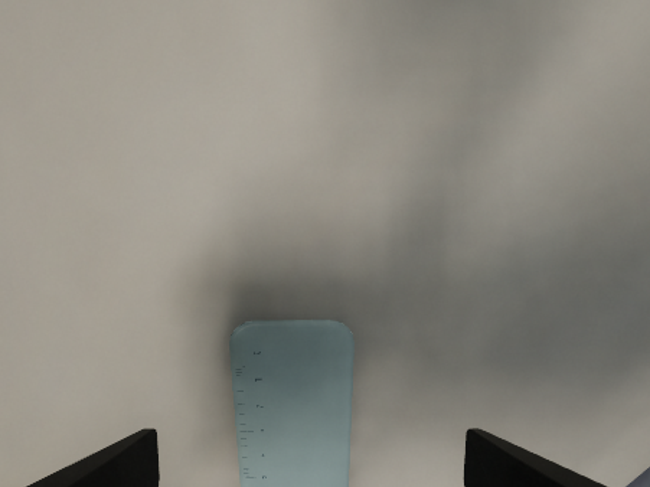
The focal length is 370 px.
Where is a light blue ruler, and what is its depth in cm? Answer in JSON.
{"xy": [310, 412], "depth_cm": 11.7}
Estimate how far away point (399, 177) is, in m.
0.098
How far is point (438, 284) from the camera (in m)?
0.107
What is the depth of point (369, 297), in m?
0.108
